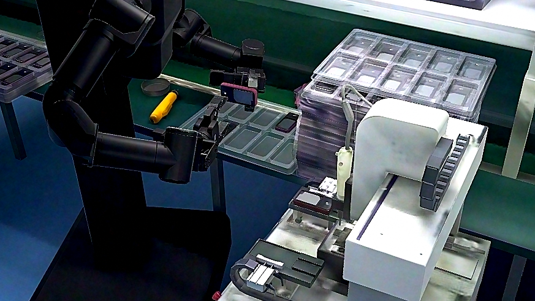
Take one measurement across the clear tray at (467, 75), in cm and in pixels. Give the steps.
True size ≈ 45.1 cm
Opposite edges: (332, 51), (485, 90)
Size in pixels = √((485 - 332)² + (90 - 51)²) = 158 px
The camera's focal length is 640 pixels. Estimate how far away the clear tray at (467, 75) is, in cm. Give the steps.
Distance from the camera = focal length × true size / size in pixels = 640 × 45.1 / 158 = 182.7 cm
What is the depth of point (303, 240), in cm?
173.1
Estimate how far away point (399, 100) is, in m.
1.381
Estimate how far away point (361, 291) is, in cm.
128.3
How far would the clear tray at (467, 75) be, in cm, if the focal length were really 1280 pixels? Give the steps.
Distance from the camera = focal length × true size / size in pixels = 1280 × 45.1 / 158 = 365.4 cm
